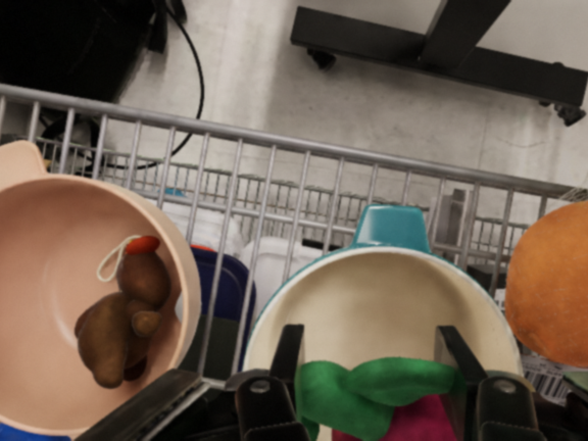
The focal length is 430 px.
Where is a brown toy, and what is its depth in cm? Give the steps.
Location: (127, 345)
Edge pixels: (97, 383), (150, 235)
Apparent size = √((150 − 97)² + (383 − 235)²) = 157 px
Physical size ≈ 6.8 cm
Distance from the camera = focal length × physical size / apparent size = 430 × 6.8 / 157 = 18.6 cm
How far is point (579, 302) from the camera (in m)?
0.195
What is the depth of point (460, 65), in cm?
87.9
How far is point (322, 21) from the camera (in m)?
0.879
